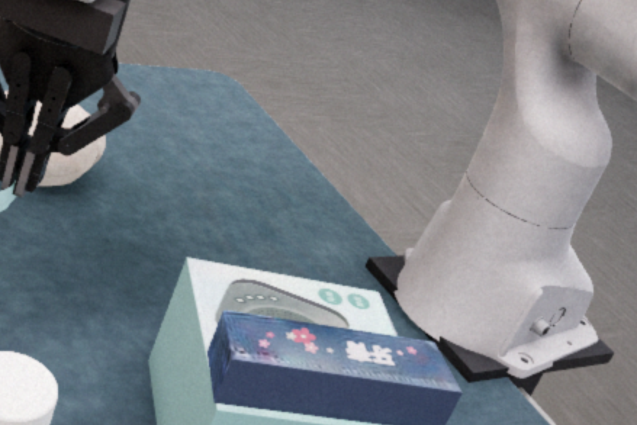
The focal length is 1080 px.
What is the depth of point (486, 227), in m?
0.97
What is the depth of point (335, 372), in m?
0.68
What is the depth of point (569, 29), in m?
0.91
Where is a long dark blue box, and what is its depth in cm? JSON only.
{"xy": [360, 361], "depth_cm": 69.8}
